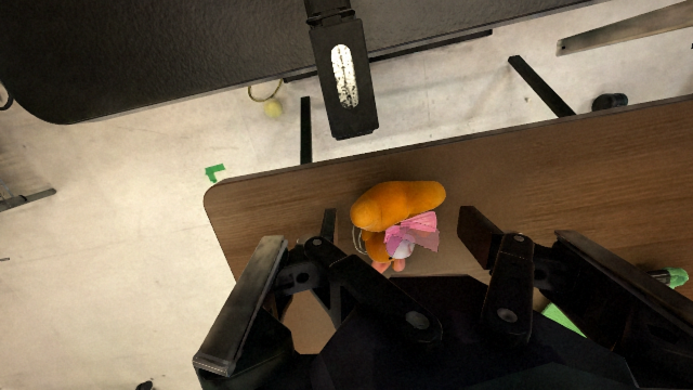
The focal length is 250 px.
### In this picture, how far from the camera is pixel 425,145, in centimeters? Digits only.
17.0

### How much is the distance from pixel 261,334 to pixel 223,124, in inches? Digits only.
36.3

